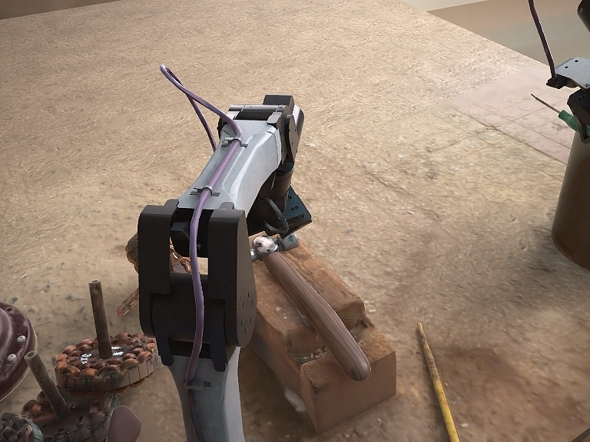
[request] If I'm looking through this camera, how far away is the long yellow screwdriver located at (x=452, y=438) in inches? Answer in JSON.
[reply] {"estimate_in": 34.4}
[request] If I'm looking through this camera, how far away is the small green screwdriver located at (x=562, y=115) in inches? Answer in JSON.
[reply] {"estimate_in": 38.6}
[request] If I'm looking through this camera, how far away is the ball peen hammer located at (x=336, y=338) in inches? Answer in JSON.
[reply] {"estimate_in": 35.0}
